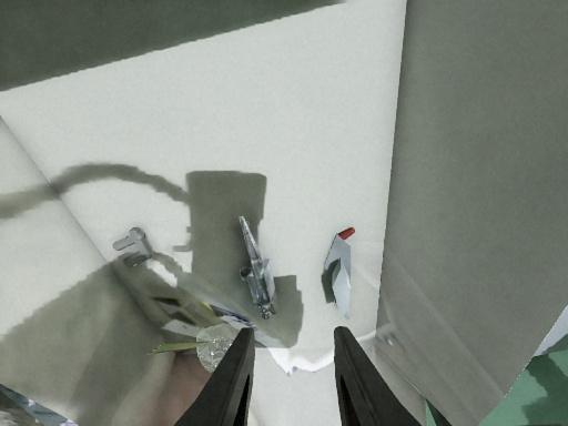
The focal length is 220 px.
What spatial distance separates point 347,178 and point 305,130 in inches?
1.35

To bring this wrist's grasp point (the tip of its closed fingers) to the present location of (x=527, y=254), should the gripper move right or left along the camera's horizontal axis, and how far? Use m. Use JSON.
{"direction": "right", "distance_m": 0.080}

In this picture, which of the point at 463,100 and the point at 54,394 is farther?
the point at 54,394

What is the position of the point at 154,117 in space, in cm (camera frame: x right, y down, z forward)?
(-6.4, -4.7, 10.9)

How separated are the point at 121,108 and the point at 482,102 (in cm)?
14.9

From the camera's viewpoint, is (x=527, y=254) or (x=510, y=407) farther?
(x=510, y=407)

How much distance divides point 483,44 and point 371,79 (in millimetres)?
38

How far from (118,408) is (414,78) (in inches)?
10.23

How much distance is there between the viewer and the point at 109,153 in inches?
4.70

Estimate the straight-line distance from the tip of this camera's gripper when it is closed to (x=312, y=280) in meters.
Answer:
0.069

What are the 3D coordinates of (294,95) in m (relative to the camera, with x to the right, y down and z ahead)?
(0.005, -0.054, 0.102)

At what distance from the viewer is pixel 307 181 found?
122 mm

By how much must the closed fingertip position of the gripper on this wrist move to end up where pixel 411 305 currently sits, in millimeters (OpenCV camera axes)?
(76, 7, 48)

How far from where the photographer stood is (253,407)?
19.3 centimetres

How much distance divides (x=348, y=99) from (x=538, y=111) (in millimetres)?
62

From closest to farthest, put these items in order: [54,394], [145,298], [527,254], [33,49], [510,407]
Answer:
[527,254] → [33,49] → [54,394] → [145,298] → [510,407]

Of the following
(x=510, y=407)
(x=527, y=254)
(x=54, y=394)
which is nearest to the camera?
(x=527, y=254)

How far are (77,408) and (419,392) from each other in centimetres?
23.2

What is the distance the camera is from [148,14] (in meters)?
0.090

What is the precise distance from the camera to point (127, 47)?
3.77 inches

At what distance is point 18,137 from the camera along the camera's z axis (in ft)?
0.385

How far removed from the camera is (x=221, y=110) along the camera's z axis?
0.106 meters

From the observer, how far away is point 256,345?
0.203 meters

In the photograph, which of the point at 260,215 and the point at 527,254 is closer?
the point at 527,254

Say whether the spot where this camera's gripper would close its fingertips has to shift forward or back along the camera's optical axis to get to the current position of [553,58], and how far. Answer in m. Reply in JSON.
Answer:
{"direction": "back", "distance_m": 0.036}

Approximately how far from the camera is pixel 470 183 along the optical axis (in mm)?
85

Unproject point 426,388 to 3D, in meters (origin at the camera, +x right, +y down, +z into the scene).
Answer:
(0.101, 0.124, 0.157)
